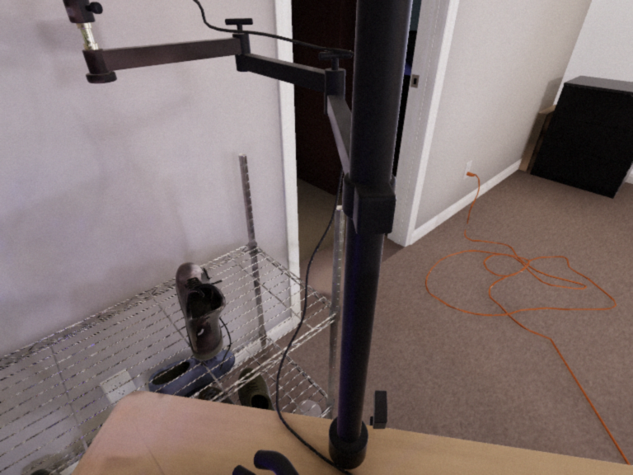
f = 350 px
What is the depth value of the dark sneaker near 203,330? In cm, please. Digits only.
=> 73.2
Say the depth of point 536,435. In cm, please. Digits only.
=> 121.5
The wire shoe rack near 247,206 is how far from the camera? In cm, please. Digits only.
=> 104.4
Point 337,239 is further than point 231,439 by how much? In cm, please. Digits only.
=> 30.4
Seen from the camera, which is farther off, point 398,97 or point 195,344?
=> point 195,344
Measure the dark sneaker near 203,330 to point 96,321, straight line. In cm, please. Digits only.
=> 36.9
